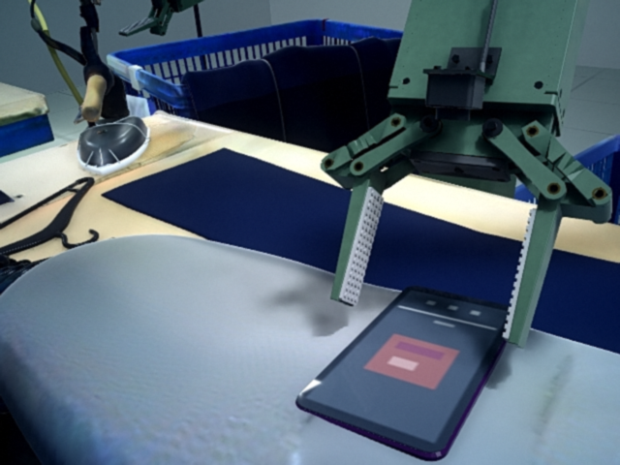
Let me know whether the black plastic hanger located at (x=60, y=225) is farther from the camera than 70 inches.

No.

From where the camera sits, does the steam iron located at (x=108, y=91) lie nearer than the phone located at (x=398, y=403)?

No.

Of the spot at (x=405, y=147) and the spot at (x=220, y=286), is the latter farther from the camera?

Yes.

Is the distance from the camera to the spot at (x=156, y=31) greater than the distance to the spot at (x=256, y=206)?

Yes.

Between the spot at (x=432, y=121) and the spot at (x=141, y=123), which is at greater depth?

The spot at (x=141, y=123).

Camera-to-spot at (x=456, y=258) range?

28.1 inches.

In the actual world, the spot at (x=256, y=206) is how far from the steam iron located at (x=108, y=91)?

18.3 inches.

